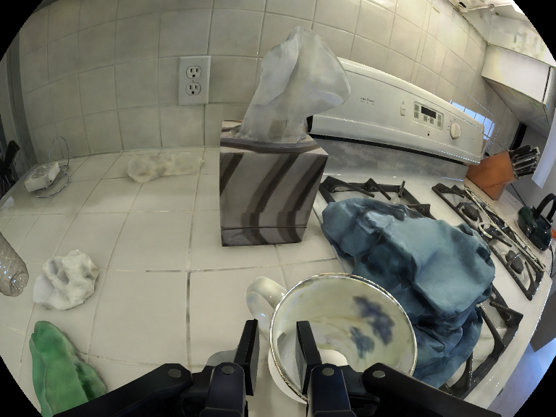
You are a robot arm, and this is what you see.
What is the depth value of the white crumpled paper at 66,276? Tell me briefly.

164 mm.

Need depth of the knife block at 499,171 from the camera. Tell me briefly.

Depth: 543 mm.

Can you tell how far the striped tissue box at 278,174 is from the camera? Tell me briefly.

217 mm, roughly.

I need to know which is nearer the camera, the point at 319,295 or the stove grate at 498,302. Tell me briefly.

Going with the point at 319,295.

